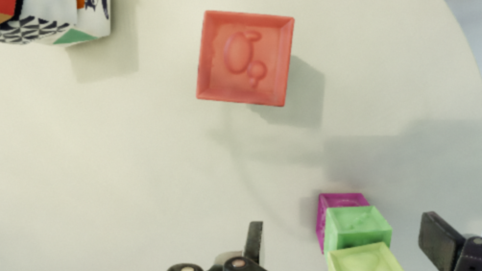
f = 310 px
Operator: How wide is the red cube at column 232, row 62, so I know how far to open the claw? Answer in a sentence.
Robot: That'd be about 0.053 m.
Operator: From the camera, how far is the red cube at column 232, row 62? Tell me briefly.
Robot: Roughly 0.174 m.
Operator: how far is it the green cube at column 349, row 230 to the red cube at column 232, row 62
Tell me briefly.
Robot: Around 0.183 m, point to point.
